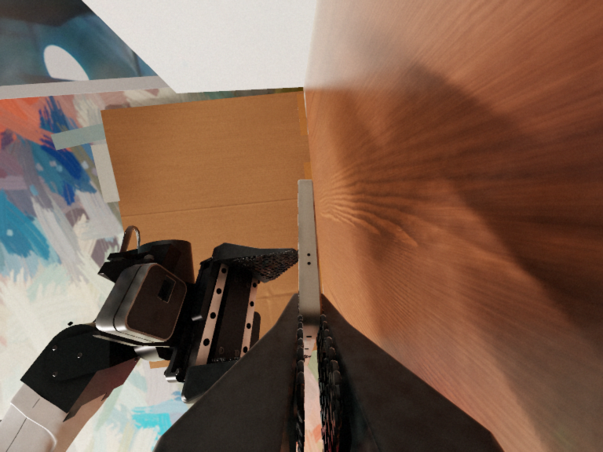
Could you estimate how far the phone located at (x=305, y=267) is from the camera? Depth: 8.7 cm.
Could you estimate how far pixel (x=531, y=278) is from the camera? Depth: 8.1 cm.
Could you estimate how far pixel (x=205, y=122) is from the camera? Depth: 64.5 cm.
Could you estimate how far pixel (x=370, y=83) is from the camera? Depth: 19.8 cm.
